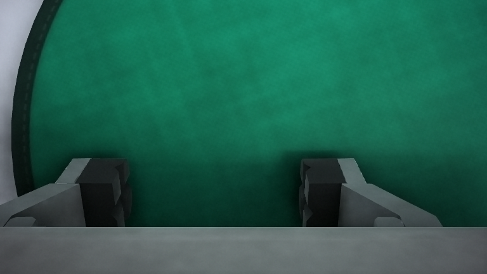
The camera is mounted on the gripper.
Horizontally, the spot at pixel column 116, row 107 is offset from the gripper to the left.
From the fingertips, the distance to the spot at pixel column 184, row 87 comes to 1.2in.
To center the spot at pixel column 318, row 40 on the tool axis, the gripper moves 1.2in right and 1.4in up.
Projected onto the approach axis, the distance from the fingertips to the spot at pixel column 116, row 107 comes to 0.6in.
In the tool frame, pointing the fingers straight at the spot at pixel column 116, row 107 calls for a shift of 1.2in left and 0.7in up.
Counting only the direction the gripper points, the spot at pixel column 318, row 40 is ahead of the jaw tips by 0.9in.
